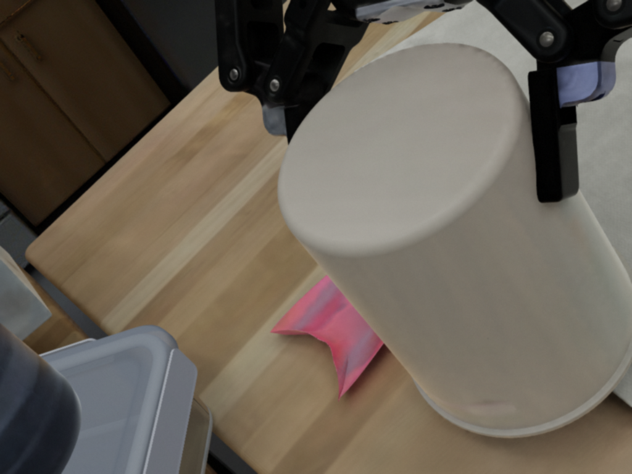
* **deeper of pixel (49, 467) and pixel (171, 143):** pixel (171, 143)
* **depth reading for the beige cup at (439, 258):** 0.21 m
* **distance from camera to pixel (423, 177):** 0.21 m
